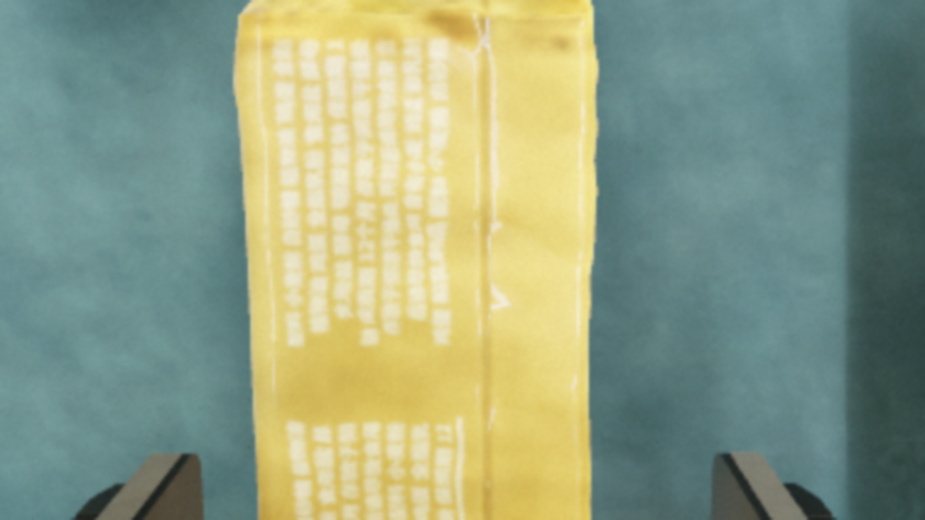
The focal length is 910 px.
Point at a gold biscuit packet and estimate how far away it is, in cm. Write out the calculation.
Location: (435, 371)
Endpoints: (247, 289), (588, 272)
Size in pixels = √((588 − 247)² + (289 − 272)²) = 341 px
True size ≈ 4.8 cm
Distance = focal length × true size ÷ size in pixels = 910 × 4.8 ÷ 341 = 12.8 cm
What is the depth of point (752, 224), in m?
0.18
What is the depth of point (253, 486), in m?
0.19
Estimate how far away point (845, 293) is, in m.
0.18
